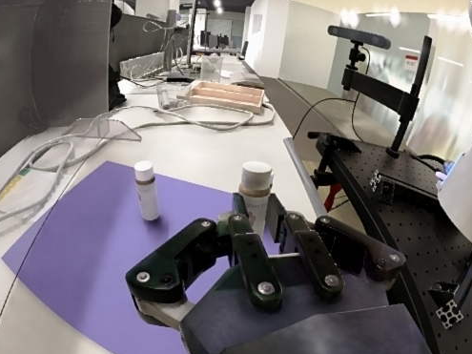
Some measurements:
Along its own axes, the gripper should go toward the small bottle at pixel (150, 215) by 10.9 centimeters left and 5.4 centimeters down.
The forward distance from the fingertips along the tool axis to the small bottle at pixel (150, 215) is 8.2 centimeters.
